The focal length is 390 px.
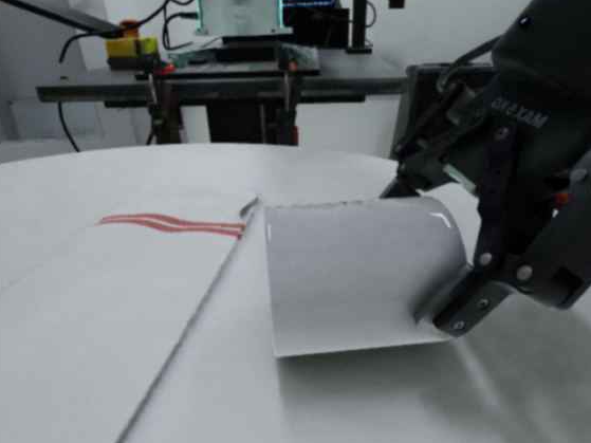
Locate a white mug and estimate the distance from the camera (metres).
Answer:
(337, 285), 0.181 metres

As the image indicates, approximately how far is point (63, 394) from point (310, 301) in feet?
0.451

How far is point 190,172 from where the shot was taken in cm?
49.4

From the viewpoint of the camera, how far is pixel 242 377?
0.694 feet

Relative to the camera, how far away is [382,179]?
457 millimetres

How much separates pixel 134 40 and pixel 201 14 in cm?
14.4

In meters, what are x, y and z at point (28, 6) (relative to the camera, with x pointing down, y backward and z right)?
(-0.436, -0.811, -0.544)

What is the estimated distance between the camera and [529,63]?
0.529ft

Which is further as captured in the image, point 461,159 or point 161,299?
point 161,299

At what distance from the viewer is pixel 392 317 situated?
0.187 meters

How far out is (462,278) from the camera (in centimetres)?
16.7

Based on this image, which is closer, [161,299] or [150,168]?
[161,299]

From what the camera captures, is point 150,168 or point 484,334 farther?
point 150,168

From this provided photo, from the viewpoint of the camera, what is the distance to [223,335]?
0.240m

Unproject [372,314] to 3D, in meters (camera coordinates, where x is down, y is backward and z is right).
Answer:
(0.044, -0.185, 0.036)

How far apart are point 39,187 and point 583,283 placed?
521 millimetres

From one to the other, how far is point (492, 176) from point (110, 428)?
0.208m

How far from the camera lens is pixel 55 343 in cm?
23.4
